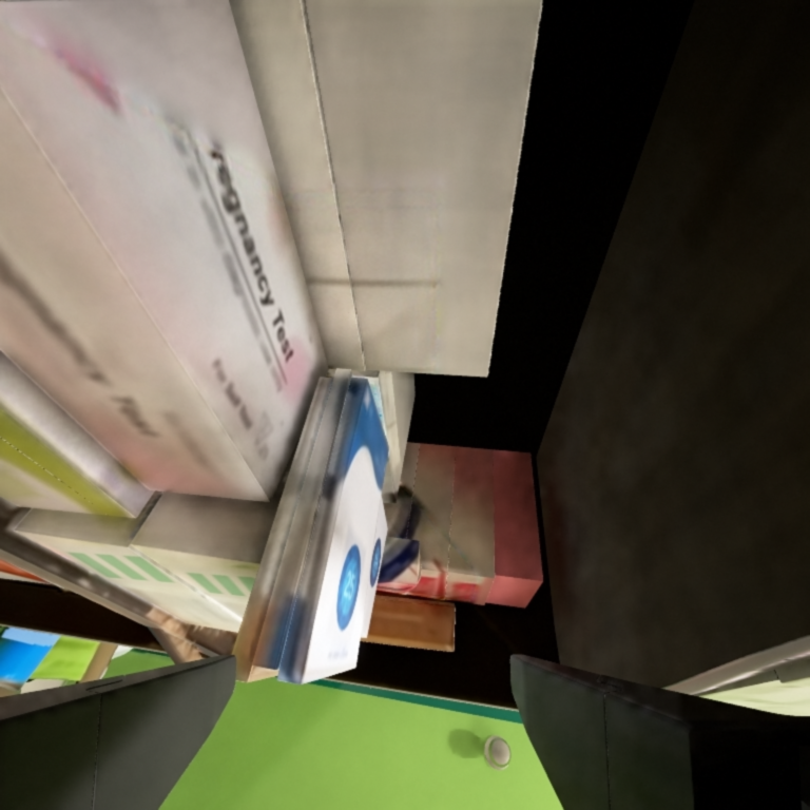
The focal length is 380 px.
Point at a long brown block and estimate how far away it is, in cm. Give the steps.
Pixel: (401, 627)
Edge pixels: (406, 646), (411, 599)
Size in pixels = sqrt((411 - 406)^2 + (646 - 599)^2) = 47 px
Actual size ≈ 4.7 cm
Distance from the camera = focal length * actual size / size in pixels = 380 * 4.7 / 47 = 38.0 cm
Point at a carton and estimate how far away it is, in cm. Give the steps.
Pixel: (435, 515)
Edge pixels: (424, 596), (434, 444)
Size in pixels = sqrt((434 - 424)^2 + (596 - 444)^2) = 152 px
Actual size ≈ 16.3 cm
Distance from the camera = focal length * actual size / size in pixels = 380 * 16.3 / 152 = 40.8 cm
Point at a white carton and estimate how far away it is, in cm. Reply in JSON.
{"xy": [407, 123], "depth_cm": 14.4}
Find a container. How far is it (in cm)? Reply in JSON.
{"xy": [407, 573], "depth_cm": 33.1}
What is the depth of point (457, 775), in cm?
93.5
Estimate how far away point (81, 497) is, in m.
0.169
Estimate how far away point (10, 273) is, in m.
0.096
